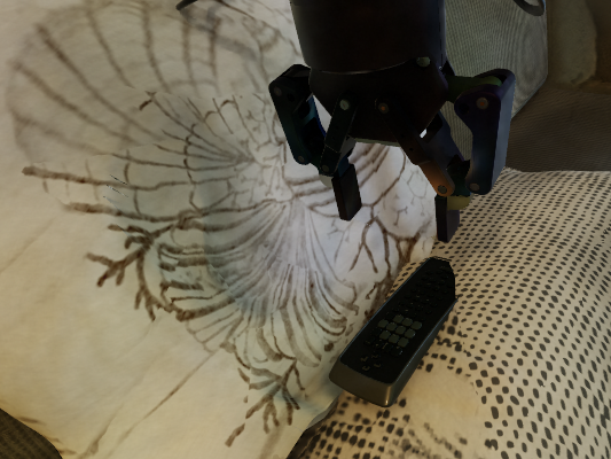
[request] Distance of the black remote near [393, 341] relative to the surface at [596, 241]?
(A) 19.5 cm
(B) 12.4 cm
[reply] (A)
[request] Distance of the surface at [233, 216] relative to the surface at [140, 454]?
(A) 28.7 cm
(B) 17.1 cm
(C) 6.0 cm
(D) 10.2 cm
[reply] (B)
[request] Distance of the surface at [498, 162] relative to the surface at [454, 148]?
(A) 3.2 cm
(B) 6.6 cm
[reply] (A)
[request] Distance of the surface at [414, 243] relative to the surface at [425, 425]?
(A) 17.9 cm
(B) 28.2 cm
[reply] (A)
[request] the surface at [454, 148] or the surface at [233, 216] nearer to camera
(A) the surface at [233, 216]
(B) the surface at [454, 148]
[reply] (B)
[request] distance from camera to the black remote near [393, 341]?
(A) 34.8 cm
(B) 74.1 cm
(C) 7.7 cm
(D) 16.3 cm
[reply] (A)
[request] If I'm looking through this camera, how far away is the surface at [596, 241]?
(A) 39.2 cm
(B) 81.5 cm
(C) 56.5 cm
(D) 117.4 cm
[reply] (A)
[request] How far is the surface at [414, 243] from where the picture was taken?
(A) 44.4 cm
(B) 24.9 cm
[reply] (A)
